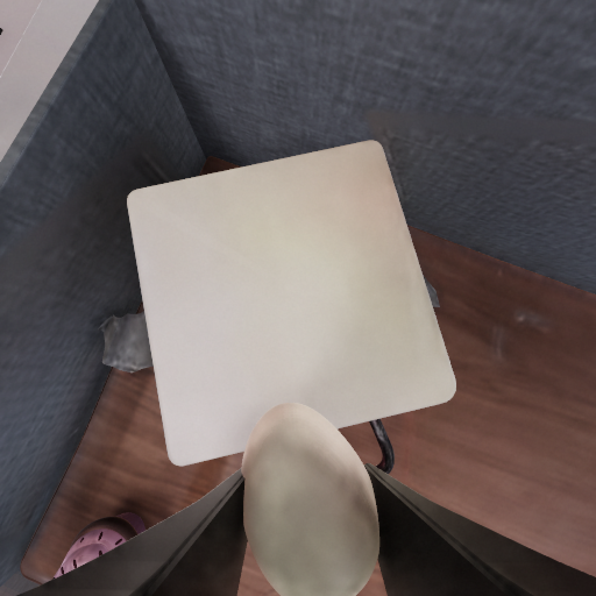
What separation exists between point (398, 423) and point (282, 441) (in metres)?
0.183

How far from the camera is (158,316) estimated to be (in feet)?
0.430

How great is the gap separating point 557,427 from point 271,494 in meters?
0.280

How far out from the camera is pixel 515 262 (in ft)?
0.850

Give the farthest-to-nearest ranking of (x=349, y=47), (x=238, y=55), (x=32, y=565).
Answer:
(x=32, y=565) > (x=238, y=55) > (x=349, y=47)

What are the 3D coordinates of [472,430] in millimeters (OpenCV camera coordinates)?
(149, 113, 218)

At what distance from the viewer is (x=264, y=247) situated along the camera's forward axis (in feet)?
0.449

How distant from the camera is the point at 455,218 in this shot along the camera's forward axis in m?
0.228

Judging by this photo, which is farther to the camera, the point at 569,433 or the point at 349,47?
the point at 569,433

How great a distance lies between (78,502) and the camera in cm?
20.9

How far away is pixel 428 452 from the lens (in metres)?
0.215

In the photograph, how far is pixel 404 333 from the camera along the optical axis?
130 millimetres

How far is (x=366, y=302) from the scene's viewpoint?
133 millimetres

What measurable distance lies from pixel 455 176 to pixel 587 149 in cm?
6.3

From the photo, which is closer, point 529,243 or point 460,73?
point 460,73

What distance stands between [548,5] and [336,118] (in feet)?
0.342

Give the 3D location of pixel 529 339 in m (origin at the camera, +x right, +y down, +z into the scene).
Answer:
(0.208, 0.037, 0.230)
